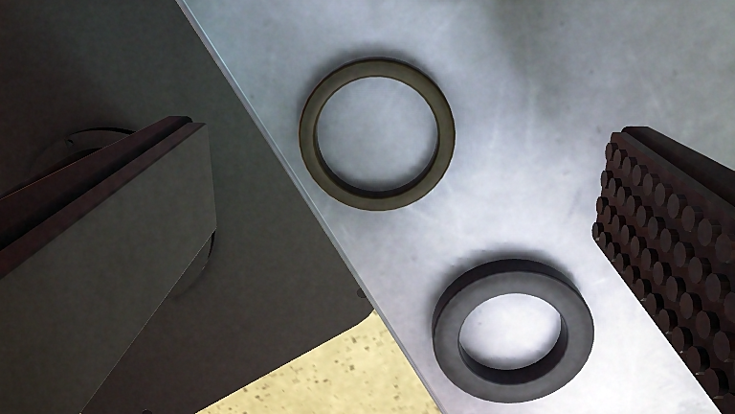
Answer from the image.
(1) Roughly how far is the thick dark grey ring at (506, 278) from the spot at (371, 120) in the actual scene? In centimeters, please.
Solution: 5.1 centimeters
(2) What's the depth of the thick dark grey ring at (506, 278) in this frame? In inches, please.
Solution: 5.5 inches
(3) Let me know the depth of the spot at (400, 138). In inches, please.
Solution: 5.3 inches
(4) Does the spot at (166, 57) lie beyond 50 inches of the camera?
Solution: nope
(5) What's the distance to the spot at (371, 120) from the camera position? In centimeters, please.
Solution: 13.4 centimeters
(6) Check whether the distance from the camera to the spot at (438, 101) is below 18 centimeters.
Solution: yep
